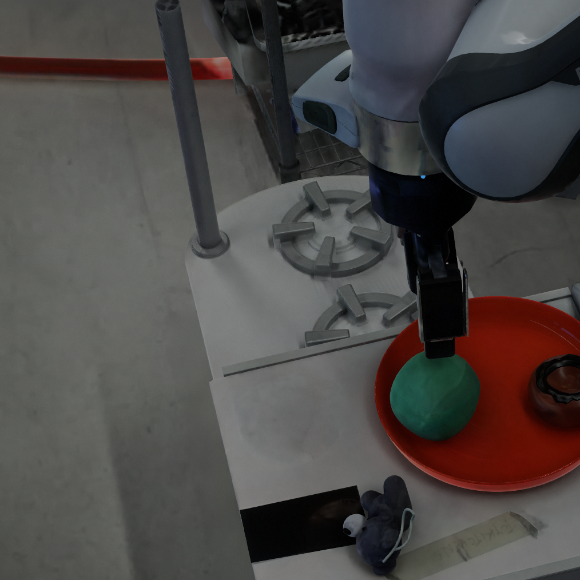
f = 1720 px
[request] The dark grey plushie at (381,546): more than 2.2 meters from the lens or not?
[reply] no
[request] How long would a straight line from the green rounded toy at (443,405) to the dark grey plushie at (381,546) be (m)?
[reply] 0.12 meters
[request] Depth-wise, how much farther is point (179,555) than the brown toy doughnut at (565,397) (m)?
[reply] 0.96 meters
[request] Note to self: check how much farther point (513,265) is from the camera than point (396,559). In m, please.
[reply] 1.31 meters
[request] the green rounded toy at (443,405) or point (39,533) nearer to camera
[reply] the green rounded toy at (443,405)
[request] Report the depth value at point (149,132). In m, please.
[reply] 2.80 meters
